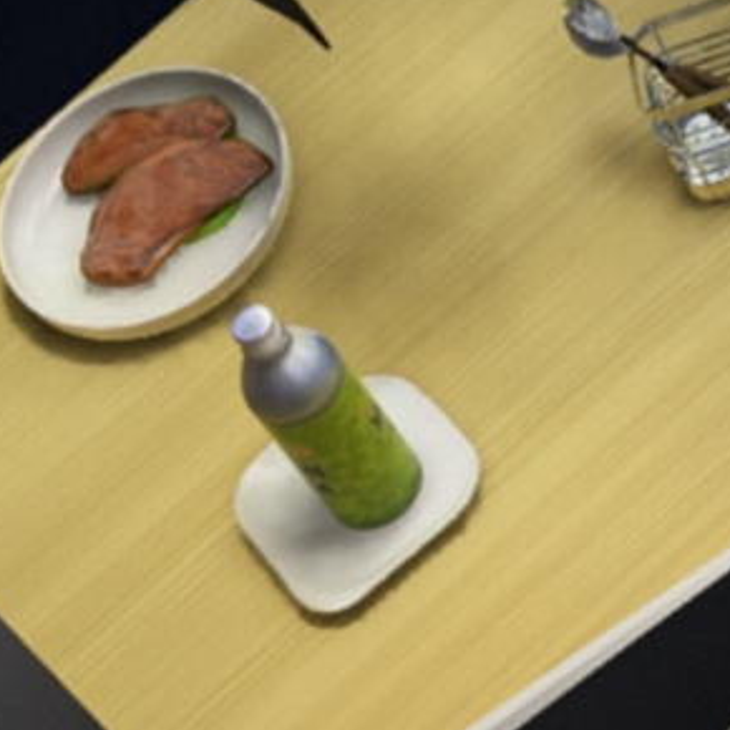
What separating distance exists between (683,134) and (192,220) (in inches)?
14.18

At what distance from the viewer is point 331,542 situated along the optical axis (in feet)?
12.260

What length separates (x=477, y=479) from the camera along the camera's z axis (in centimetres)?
370.9

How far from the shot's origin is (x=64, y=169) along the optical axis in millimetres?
3974

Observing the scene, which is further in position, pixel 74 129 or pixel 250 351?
pixel 74 129

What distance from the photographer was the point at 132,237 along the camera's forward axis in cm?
391.7

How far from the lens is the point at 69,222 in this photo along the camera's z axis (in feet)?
13.018

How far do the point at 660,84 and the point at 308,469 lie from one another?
334 mm

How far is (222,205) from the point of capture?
12.823 ft

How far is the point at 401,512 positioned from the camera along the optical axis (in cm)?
372.0

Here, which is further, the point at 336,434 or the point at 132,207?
the point at 132,207

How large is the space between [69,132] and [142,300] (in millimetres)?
148

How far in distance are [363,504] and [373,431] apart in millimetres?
53

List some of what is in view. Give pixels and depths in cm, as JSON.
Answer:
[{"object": "white oval plate", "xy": [33, 217], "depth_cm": 397.5}, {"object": "steak", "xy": [210, 169], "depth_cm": 392.6}, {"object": "fork", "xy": [605, 28], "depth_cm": 371.8}, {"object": "meat", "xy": [101, 144], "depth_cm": 397.0}]

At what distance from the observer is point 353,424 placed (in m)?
3.657

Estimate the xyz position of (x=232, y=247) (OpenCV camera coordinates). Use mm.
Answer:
(-84, -75, 3901)

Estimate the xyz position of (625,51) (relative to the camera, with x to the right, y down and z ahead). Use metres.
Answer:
(0.158, -0.190, 3.729)
